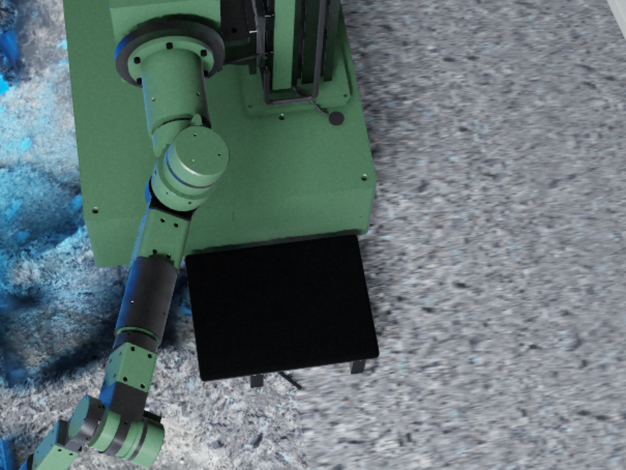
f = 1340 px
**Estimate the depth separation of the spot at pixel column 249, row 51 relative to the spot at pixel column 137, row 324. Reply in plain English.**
It's 40 centimetres farther away.

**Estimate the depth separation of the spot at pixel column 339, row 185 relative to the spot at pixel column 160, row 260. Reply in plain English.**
It's 44 centimetres farther away.

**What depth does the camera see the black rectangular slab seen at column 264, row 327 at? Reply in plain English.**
Its depth is about 237 centimetres.

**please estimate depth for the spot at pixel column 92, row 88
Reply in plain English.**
The spot at pixel column 92, row 88 sits about 241 centimetres away.

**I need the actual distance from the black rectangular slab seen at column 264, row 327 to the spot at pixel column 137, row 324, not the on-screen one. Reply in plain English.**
They're about 55 centimetres apart.

